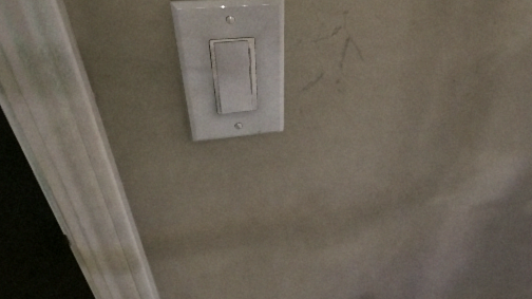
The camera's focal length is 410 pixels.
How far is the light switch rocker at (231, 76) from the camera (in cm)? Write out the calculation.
Physical span ≈ 2.5 cm
Endpoints: (217, 78), (249, 74)
Apparent span = √((249 − 217)² + (78 − 74)²) = 32 px
Distance = focal length × physical span ÷ apparent span = 410 × 2.5 ÷ 32 = 32.0 cm
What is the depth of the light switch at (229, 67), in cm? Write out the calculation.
Physical span ≈ 7.7 cm
Endpoints: (181, 70), (283, 65)
Apparent span = √((283 − 181)² + (70 − 65)²) = 102 px
Distance = focal length × physical span ÷ apparent span = 410 × 7.7 ÷ 102 = 31.0 cm
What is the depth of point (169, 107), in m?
0.331
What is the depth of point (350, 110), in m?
0.373
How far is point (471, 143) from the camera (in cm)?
43.4
